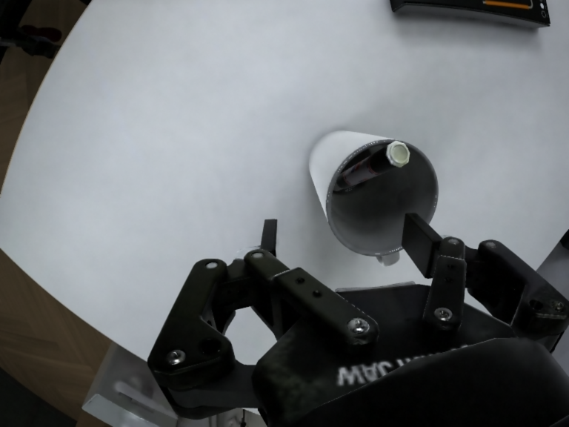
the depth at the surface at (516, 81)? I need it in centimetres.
28.0 centimetres
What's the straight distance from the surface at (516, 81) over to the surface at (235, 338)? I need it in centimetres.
52.9 centimetres
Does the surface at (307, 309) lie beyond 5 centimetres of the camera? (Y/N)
Y
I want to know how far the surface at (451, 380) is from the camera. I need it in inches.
1.3 inches
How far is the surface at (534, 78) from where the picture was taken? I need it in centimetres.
27.8 centimetres
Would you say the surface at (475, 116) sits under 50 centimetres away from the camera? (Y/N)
Y
